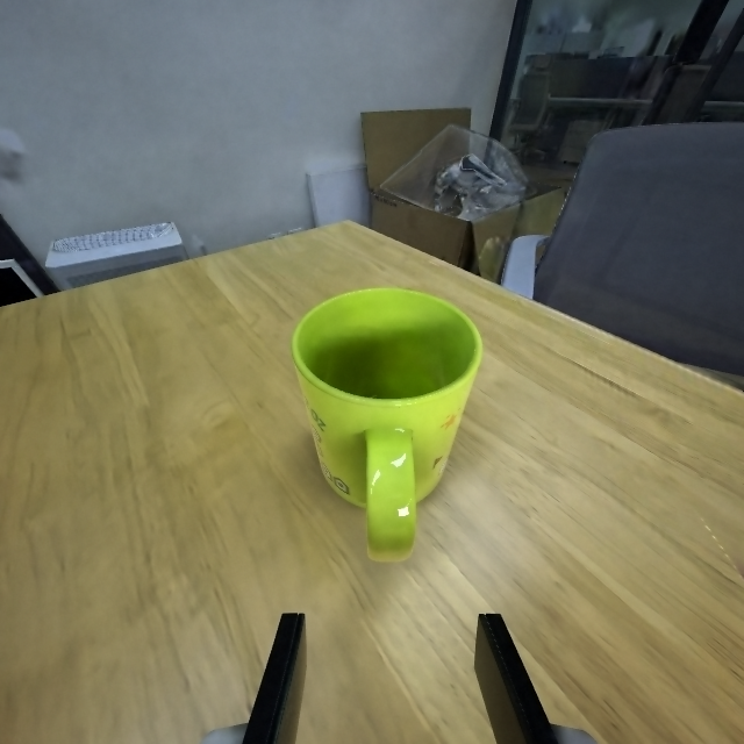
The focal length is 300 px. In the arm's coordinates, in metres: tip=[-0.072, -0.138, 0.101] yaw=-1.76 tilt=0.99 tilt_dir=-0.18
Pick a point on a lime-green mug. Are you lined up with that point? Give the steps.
Lime-green mug: at (387, 377)
Going straight down, the gripper lands at: (387, 640)
Error right in the image ≈ 0.004 m
Error up in the image ≈ 0.136 m
Image right, in the arm's axes = (cos(yaw), sin(yaw)) = (cos(-1.76), sin(-1.76)) = (-0.188, -0.982)
Image up, in the arm's axes = (-sin(yaw), cos(yaw)) = (0.982, -0.188)
Move = error right * image right + error up * image up = 0.004 * (-0.188, -0.982) + 0.136 * (0.982, -0.188) = (0.133, -0.029) m
New position = tip + move = (-0.072, -0.138) + (0.133, -0.029) = (0.061, -0.167) m
Length of the move = sqrt(0.133^2 + (-0.029)^2) = 0.136 m
Lined up (within 0.02 m)? 0.136 >= 0.02, so no
